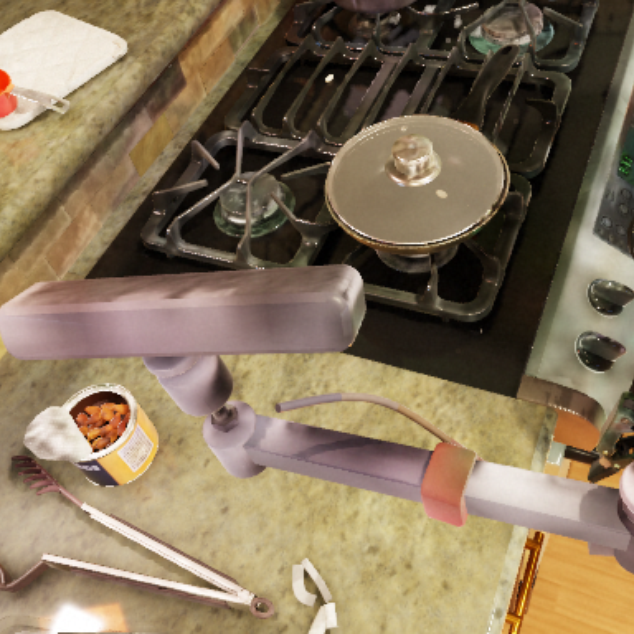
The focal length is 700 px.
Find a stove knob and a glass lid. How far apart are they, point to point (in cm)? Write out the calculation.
Stove knob: pixel (588, 350), depth ≈ 72.8 cm
Glass lid: pixel (402, 169), depth ≈ 73.7 cm
Offset in the image plane ≈ 27.3 cm
Depth offset = 73.7 − 72.8 = 0.9 cm
Total distance = √(offset in the image plane² + depth offset²) = √(27.3² + 0.9²) = 27.3 cm
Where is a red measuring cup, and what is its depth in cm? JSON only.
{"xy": [0, 101], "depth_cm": 80.6}
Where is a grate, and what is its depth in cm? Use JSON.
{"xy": [387, 78], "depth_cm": 101.4}
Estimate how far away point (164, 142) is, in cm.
103.9
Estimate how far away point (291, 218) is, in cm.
82.8
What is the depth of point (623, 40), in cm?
101.6
